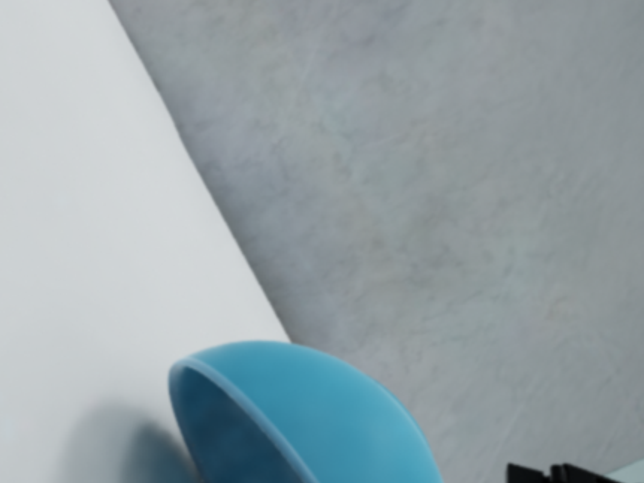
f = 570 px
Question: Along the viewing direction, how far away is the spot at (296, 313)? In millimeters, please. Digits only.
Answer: 795

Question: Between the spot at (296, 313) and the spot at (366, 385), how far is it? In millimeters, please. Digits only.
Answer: 583

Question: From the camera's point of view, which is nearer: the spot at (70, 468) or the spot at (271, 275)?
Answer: spot at (70, 468)

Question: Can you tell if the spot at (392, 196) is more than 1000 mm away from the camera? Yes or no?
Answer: No

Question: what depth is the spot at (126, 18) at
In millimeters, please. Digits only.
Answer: 675

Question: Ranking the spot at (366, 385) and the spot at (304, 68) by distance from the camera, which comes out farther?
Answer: spot at (304, 68)

